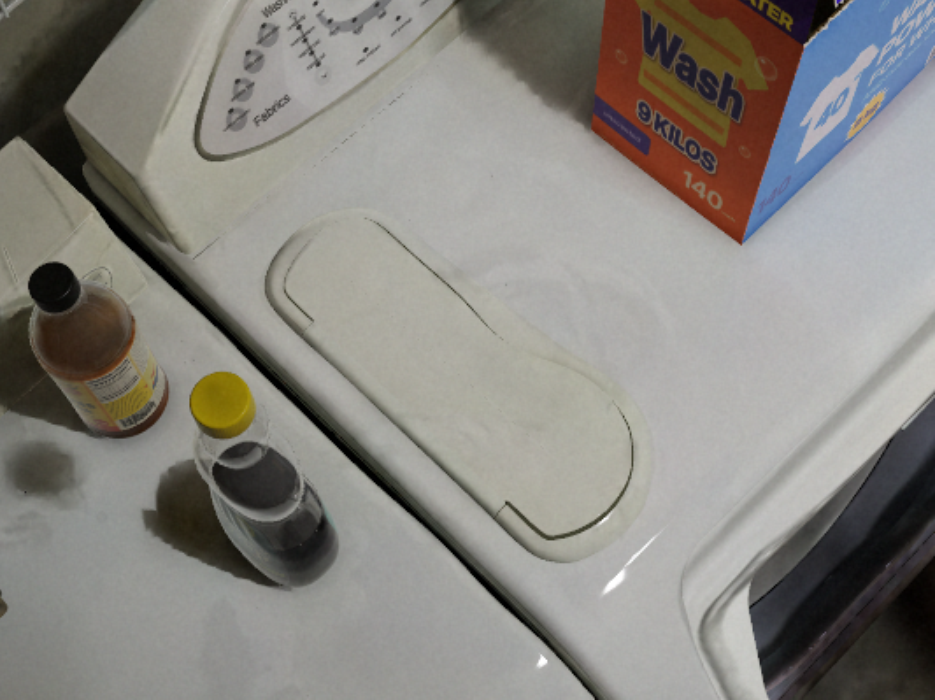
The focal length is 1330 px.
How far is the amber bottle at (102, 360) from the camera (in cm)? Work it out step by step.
Actual span ≈ 6.5 cm
Opposite edges: (59, 387), (143, 336)
Span in the image = √((143 − 59)² + (387 − 336)²) = 98 px
Distance = focal length × actual span / span in the image = 1330 × 6.5 / 98 = 88.2 cm
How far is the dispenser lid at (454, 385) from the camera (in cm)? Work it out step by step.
Actual span ≈ 30.0 cm
Opposite edges: (291, 265), (613, 502)
Span in the image = √((613 − 291)² + (502 − 265)²) = 400 px
Distance = focal length × actual span / span in the image = 1330 × 30.0 / 400 = 99.8 cm
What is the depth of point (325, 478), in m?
0.959
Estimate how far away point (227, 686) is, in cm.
90.5
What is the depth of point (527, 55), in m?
1.089
